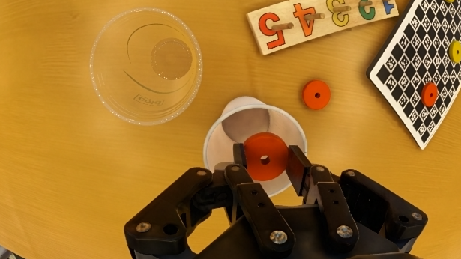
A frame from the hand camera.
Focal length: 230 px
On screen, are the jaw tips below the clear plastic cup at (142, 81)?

yes

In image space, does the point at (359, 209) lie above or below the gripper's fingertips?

below

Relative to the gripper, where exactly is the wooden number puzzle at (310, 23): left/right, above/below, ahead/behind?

right 7.2 cm / up 11.3 cm / forward 11.5 cm

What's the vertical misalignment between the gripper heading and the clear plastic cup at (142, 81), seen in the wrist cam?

up 4.4 cm

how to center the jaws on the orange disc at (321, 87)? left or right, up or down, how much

right 9.0 cm / up 3.6 cm

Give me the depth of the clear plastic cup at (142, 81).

23.8 cm

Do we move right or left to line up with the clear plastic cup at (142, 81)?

left

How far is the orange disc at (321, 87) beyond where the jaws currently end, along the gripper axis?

11.6 cm

